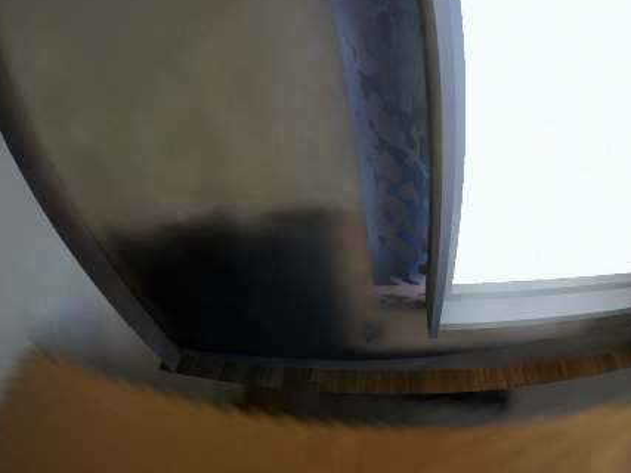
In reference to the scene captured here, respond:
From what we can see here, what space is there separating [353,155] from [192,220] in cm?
46.0

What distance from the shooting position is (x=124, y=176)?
2.497 feet

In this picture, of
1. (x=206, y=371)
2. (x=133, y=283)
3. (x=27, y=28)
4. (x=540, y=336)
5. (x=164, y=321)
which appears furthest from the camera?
(x=206, y=371)

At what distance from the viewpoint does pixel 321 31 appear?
487 millimetres

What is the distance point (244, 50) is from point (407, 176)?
1.328 feet

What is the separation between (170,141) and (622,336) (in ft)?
5.49

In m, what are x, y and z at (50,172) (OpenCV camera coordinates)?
(-0.837, -0.213, 0.780)

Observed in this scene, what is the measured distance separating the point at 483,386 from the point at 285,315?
0.78 metres

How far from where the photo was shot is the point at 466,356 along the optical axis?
103.1 centimetres

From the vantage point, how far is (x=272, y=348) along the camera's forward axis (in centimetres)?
118.2

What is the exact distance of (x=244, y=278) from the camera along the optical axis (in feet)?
3.08

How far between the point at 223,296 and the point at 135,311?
1.480 ft

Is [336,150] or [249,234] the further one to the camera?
[249,234]

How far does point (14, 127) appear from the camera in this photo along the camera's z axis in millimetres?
626

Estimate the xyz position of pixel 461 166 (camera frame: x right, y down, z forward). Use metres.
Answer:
(0.265, -0.130, 0.543)

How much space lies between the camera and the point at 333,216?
0.74 meters

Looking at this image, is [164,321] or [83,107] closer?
[83,107]

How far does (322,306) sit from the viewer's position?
3.154 feet

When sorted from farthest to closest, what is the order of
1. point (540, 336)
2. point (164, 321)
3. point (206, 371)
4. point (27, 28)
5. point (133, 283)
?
point (206, 371) > point (164, 321) > point (133, 283) > point (540, 336) > point (27, 28)

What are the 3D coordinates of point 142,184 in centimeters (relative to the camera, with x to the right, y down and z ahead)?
(-45.5, -14.2, 76.8)

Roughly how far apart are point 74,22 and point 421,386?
1533 millimetres

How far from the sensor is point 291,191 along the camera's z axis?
0.72m
